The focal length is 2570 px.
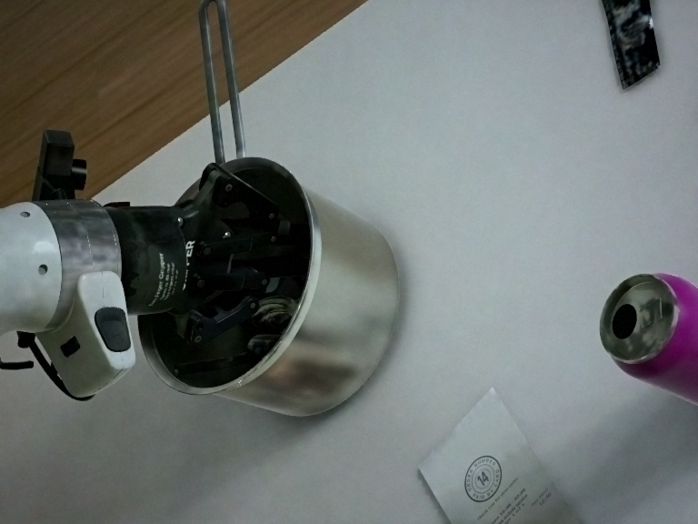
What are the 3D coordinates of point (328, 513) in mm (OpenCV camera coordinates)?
(-14, 178, 1815)

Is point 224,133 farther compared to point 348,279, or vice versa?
point 224,133

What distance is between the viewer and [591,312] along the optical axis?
170.3cm

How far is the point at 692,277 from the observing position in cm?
165.3

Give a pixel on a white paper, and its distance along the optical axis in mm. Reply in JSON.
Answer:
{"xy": [495, 456], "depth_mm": 1720}

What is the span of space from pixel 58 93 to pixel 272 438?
1655 millimetres

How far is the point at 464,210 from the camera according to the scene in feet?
5.946

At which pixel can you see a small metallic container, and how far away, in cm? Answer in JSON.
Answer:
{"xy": [259, 351], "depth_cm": 186.4}

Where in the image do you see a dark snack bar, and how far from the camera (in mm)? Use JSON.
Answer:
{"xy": [629, 21], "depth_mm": 1752}

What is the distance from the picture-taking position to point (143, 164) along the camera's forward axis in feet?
6.825

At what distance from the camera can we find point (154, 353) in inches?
72.23

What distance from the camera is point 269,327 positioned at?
1.898 m

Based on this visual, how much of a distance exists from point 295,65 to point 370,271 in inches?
9.85

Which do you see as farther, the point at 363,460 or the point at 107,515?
the point at 107,515

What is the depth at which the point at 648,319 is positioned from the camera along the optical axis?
4.952ft

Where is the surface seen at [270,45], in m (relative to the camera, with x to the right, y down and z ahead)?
(-0.097, -0.269, 3.183)

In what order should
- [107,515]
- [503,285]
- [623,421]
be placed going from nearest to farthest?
[623,421]
[503,285]
[107,515]

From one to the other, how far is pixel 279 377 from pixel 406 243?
14.5 centimetres

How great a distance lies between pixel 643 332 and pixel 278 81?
56.4 cm

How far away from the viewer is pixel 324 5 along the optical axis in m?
3.136
